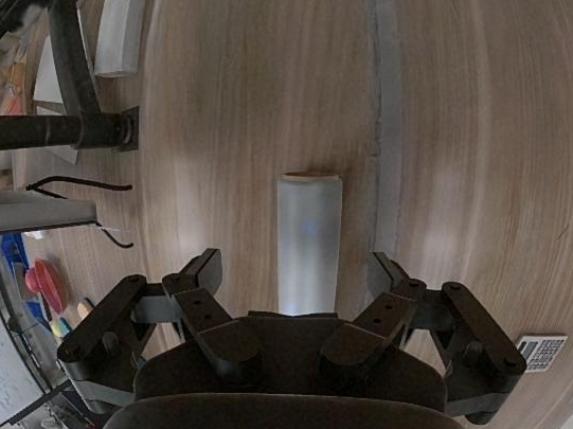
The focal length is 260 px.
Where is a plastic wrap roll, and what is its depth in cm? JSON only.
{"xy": [310, 221], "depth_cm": 17.0}
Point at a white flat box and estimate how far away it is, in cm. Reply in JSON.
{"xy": [122, 60], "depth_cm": 26.0}
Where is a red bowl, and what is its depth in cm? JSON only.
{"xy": [53, 289], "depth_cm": 48.6}
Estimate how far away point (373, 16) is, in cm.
17.3
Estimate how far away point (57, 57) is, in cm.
20.6
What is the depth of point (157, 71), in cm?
23.7
